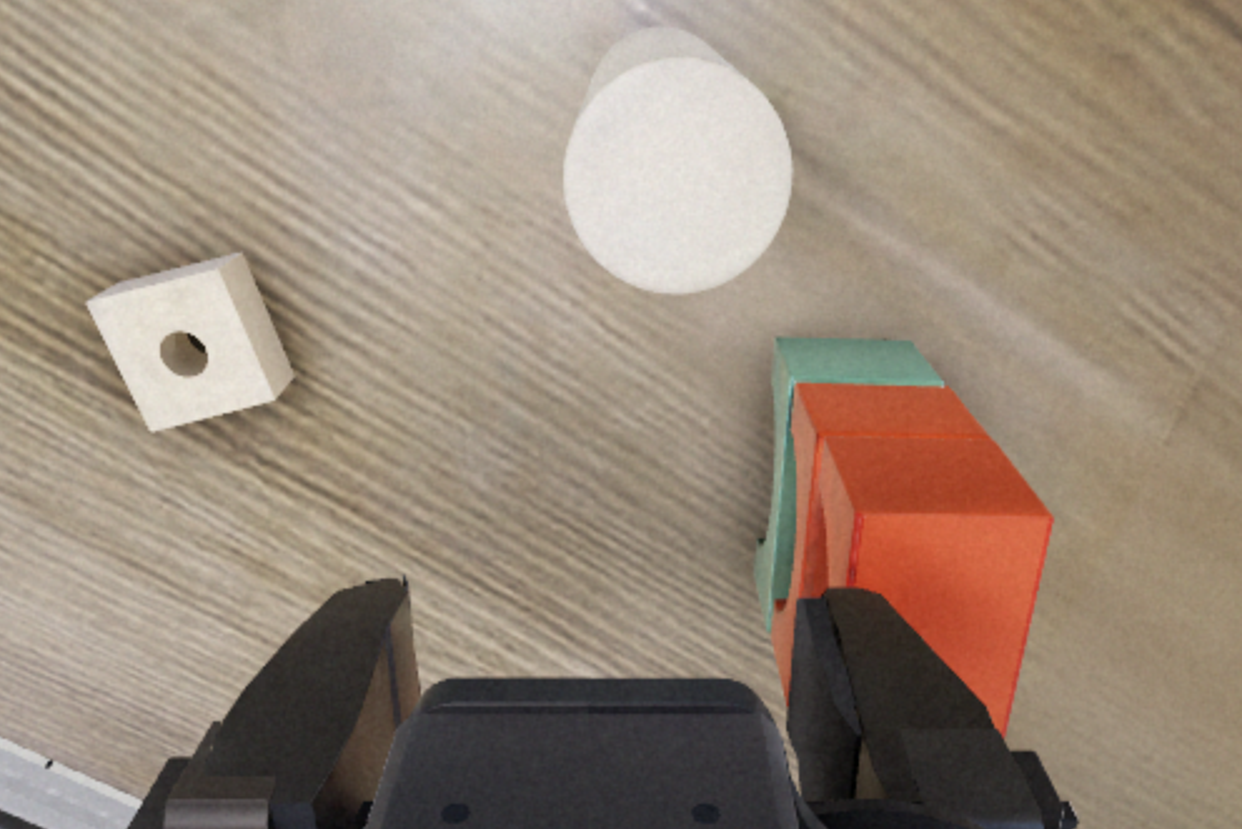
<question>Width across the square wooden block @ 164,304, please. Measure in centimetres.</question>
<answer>3.2</answer>
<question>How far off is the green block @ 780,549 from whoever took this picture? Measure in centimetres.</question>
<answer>23.0</answer>
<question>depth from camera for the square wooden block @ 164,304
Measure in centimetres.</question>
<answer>21.9</answer>
